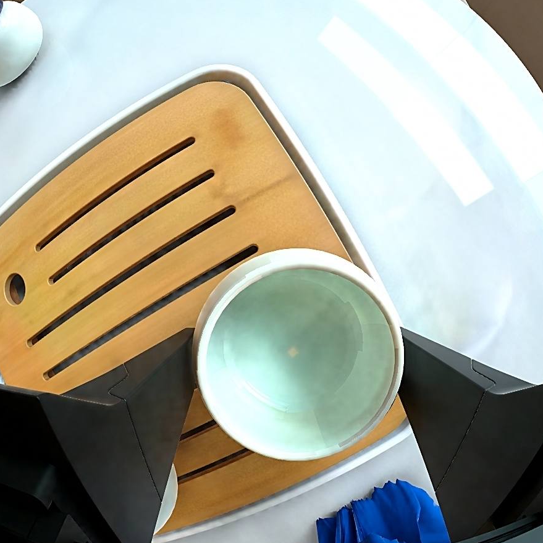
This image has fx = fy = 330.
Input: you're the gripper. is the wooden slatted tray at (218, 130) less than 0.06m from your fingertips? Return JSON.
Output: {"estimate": false}
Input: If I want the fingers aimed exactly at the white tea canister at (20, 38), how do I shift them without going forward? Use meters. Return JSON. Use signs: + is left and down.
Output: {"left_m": 0.17, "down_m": -0.17}
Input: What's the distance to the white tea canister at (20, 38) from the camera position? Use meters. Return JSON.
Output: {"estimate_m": 0.12}
